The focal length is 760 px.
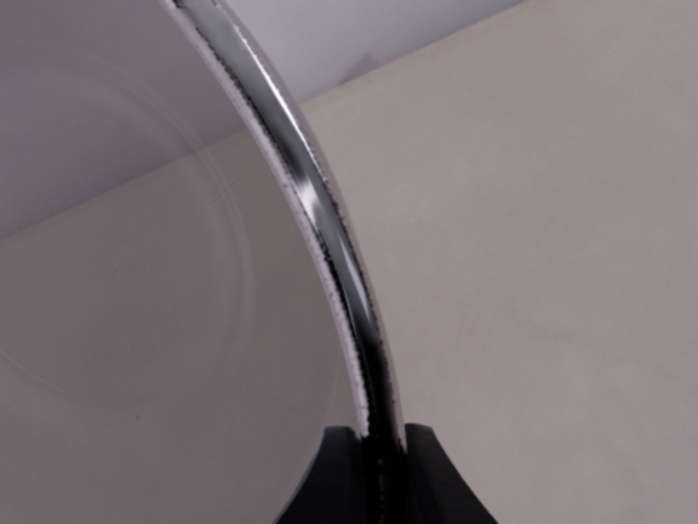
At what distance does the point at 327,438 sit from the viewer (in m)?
0.117

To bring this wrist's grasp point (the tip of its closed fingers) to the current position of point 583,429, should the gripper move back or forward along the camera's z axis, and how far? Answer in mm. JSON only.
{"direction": "forward", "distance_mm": 109}

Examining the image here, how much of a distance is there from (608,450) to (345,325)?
16.1cm

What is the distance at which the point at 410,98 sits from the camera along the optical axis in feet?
1.088

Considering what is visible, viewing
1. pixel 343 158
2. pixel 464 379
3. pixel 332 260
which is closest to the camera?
pixel 332 260

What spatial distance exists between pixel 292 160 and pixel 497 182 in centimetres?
21.0

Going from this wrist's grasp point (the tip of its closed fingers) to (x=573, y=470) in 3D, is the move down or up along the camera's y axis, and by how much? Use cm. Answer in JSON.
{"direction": "down", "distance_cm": 2.8}

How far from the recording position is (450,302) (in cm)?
27.8

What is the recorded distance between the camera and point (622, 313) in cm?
24.5

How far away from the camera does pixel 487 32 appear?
1.070 feet

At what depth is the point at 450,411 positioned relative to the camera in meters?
0.260

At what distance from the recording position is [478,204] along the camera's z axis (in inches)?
11.44

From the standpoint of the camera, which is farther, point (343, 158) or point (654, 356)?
point (343, 158)

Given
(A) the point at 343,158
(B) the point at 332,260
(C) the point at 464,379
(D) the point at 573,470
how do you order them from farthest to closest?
(A) the point at 343,158, (C) the point at 464,379, (D) the point at 573,470, (B) the point at 332,260

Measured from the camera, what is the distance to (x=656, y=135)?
0.266 metres

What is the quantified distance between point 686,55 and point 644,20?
0.083ft

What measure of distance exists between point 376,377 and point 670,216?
186mm

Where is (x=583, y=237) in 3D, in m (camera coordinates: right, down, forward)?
(0.081, -0.009, 0.263)

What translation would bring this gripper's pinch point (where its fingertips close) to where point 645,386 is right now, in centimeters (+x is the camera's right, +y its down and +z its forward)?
(8.6, 0.3, 10.5)

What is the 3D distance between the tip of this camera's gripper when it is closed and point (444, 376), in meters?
0.143

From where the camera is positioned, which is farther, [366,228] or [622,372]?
[366,228]

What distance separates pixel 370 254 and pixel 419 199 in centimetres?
2.9

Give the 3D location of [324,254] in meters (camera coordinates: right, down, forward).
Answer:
(-0.003, -0.001, 0.094)

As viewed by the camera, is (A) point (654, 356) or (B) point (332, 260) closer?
(B) point (332, 260)

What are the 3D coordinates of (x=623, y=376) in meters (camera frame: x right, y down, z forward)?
(0.085, 0.036, 0.236)

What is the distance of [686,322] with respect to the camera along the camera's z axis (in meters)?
0.234

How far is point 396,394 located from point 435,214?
0.666ft
